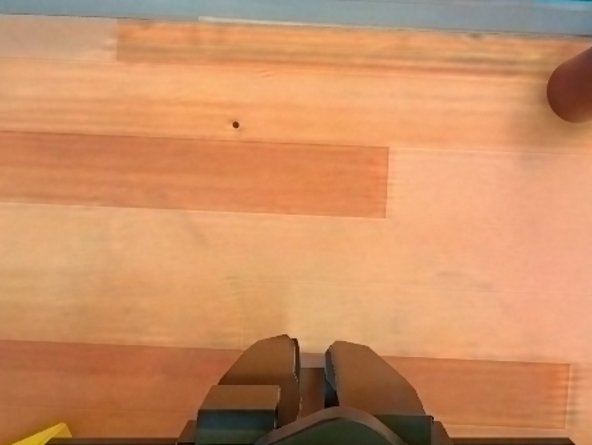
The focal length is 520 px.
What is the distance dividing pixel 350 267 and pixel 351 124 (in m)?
0.06

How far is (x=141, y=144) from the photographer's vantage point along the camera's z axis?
0.23 meters

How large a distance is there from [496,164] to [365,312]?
0.277 feet

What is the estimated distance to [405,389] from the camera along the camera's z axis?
0.10 m

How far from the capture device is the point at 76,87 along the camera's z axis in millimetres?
225

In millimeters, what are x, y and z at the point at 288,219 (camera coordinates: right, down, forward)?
(-3, -1, 224)

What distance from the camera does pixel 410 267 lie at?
0.733 feet

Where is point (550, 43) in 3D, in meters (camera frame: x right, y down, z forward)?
(0.106, -0.075, 0.217)

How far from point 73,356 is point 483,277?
18.1cm

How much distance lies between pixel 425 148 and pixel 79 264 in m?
0.16

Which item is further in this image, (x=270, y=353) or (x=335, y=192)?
(x=335, y=192)

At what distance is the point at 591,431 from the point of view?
0.733ft

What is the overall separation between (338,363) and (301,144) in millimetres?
125

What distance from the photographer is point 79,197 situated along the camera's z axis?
227 mm

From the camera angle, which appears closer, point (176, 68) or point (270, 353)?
point (270, 353)

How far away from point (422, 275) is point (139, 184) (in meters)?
0.13

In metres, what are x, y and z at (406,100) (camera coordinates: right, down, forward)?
(0.047, -0.051, 0.220)

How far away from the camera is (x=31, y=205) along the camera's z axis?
8.99 inches

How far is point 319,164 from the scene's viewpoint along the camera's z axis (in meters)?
0.22

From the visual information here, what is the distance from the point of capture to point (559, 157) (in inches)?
8.62
